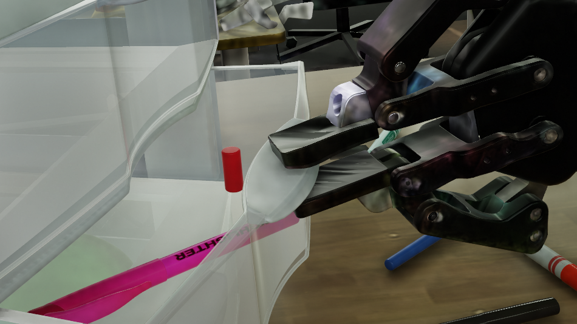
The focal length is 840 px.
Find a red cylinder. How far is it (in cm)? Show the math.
Position in the image: (232, 163)
Opposite edges: (230, 146), (235, 192)
Apparent span = √((235 - 230)² + (192 - 146)²) = 46 px
Actual span ≈ 2.5 cm
Distance = focal length × actual span / apparent span = 840 × 2.5 / 46 = 45.7 cm
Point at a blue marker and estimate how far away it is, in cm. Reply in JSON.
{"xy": [397, 263], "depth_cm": 61.7}
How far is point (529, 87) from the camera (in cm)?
31.4
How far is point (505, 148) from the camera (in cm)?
31.9
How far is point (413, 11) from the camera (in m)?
0.308
